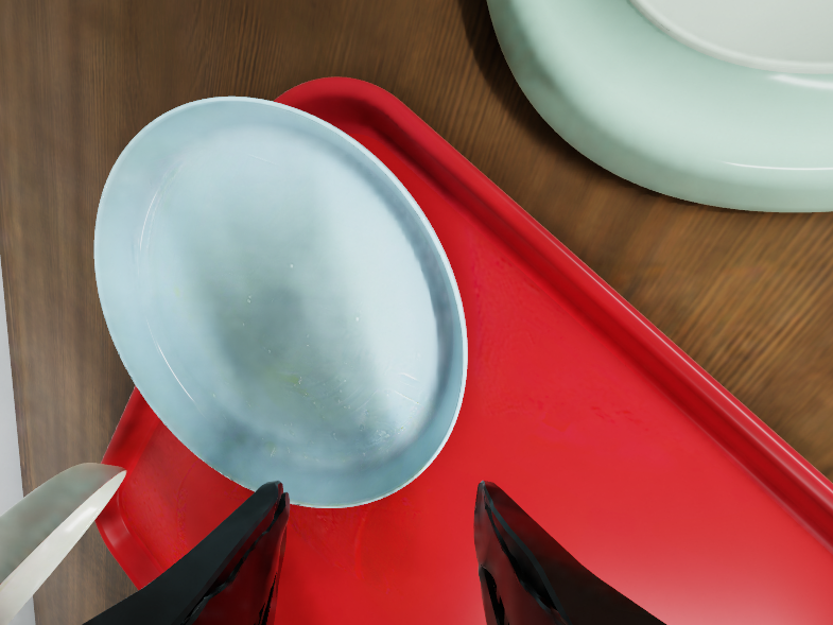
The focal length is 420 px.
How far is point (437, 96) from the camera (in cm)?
15.5
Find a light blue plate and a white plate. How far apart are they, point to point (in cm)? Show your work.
Light blue plate: pixel (306, 360), depth: about 20.2 cm
White plate: pixel (59, 510), depth: about 18.1 cm
Gap across the image: about 12.0 cm
Depth gap = 20.2 - 18.1 = 2.1 cm
Total distance = sqrt(gap across the image^2 + depth gap^2) = sqrt(12.0^2 + 2.1^2) = 12.2 cm
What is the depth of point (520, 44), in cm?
12.4
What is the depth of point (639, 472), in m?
0.15
